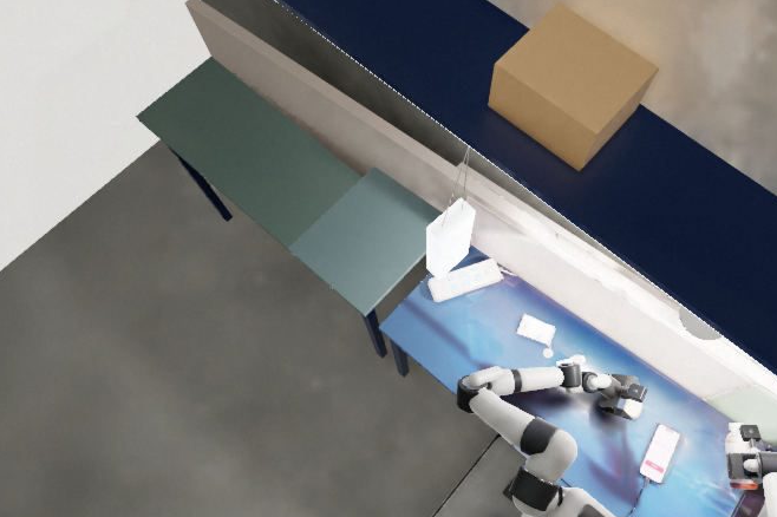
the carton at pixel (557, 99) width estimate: 0.3 meters
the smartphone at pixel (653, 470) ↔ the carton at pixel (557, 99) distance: 1.1 meters
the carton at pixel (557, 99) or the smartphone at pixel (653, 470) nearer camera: the carton
